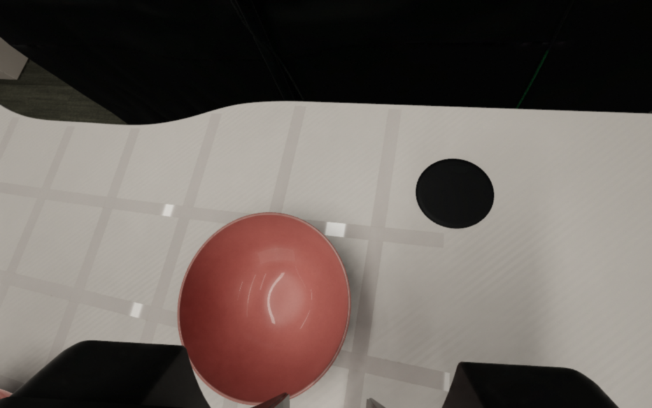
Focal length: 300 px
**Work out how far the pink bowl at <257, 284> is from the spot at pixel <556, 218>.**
0.239 metres

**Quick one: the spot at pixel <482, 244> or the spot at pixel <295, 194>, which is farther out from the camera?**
the spot at pixel <295, 194>

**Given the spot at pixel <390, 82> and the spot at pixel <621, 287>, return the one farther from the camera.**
the spot at pixel <390, 82>

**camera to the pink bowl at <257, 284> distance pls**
0.249 metres

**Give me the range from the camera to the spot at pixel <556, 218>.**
0.227 metres

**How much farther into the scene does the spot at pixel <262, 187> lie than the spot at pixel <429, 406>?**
0.073 metres

